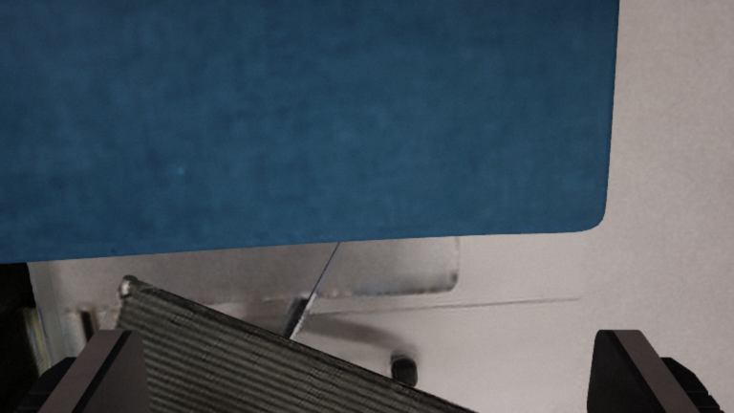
Prompt: Farther one, the point at <127, 333> or the point at <288, 69>?
Response: The point at <288, 69>

Prompt: Farther one, the point at <294, 21> or the point at <16, 352>?
Response: The point at <16, 352>

Prompt: Farther one, the point at <381, 88> or the point at <649, 375>?
Response: The point at <381, 88>

Prompt: What's the camera depth reading for the point at <208, 360>?
Response: 80.2 centimeters

